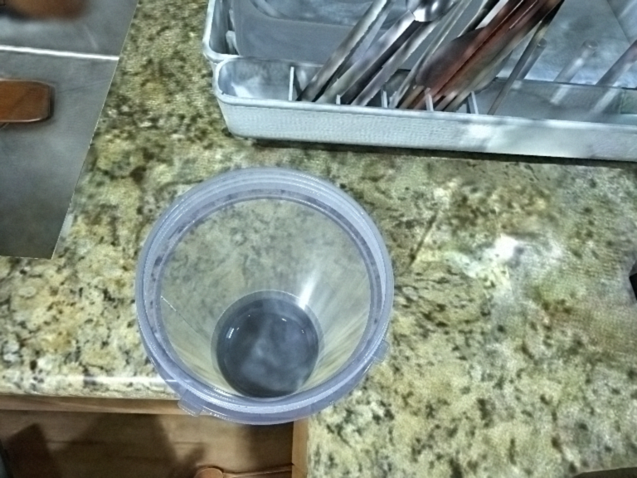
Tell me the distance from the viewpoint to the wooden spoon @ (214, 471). 981 millimetres
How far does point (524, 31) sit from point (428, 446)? 278 millimetres
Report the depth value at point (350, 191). 366 millimetres
